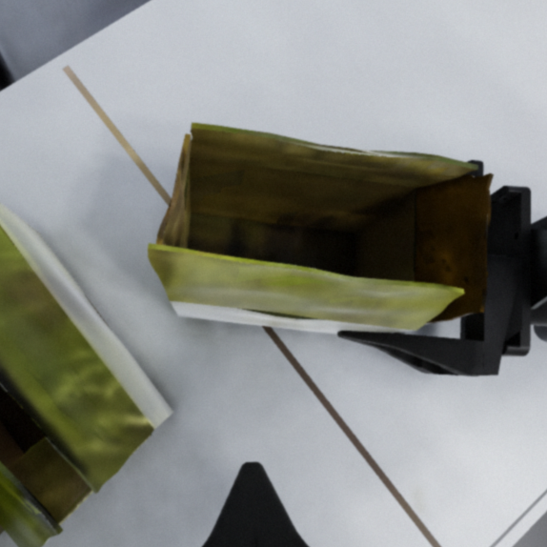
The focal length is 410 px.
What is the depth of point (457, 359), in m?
0.233
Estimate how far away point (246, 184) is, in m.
0.244
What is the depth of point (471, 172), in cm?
24.1
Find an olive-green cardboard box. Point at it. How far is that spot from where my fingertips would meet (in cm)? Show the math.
Where the fingertips would meet: at (252, 481), depth ~ 10.6 cm
Olive-green cardboard box: at (272, 255), depth ~ 30.1 cm
Forward = object depth - fingertip depth = 30.1 - 10.6 = 19.5 cm
Right of the fingertips ~ 1.7 cm
Down from the fingertips ~ -9.2 cm
Total distance = sqrt(forward**2 + right**2 + down**2) = sqrt(19.5**2 + 1.7**2 + (-9.2)**2) = 21.6 cm
